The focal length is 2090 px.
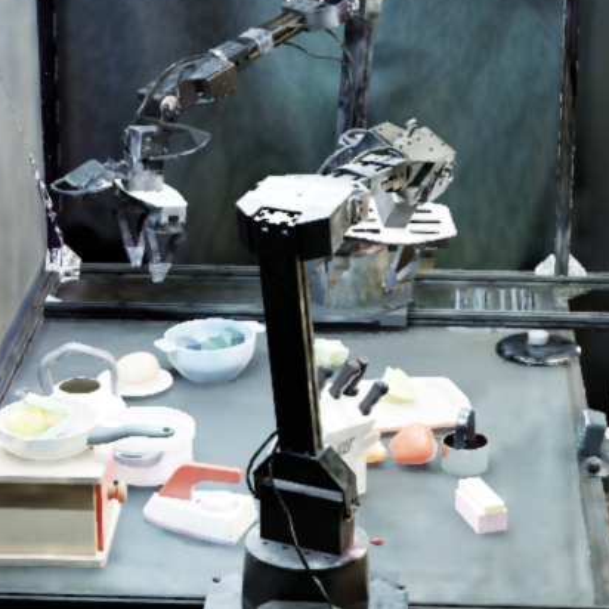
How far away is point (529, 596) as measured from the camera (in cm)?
219.3

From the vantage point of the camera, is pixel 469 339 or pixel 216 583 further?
pixel 469 339

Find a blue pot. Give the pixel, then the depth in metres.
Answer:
(231, 361), 2.711 metres

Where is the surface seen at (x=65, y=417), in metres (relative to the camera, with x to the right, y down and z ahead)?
(-0.262, 0.124, 2.288)

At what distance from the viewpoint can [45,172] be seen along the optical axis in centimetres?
309.3

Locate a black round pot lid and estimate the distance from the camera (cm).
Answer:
[560, 349], 281.7 cm

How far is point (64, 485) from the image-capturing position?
222.0 centimetres

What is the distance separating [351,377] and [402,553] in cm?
20.7

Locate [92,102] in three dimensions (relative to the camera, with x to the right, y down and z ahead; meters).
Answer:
(-0.309, -0.294, 3.048)

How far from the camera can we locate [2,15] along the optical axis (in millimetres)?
2755

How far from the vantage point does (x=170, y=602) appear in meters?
2.14

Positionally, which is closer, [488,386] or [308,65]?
[488,386]

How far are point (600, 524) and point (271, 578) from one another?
0.49 metres

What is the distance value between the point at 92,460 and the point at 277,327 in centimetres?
38.2

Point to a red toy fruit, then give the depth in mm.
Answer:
[414, 439], 2475 mm

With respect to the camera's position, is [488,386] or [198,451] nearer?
[198,451]

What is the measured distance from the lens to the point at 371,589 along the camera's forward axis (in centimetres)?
213.5

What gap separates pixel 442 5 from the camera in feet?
9.80

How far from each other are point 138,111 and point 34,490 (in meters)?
0.58

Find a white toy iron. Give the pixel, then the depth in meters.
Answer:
[203, 510], 2.317 meters

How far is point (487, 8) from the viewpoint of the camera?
2.97 meters
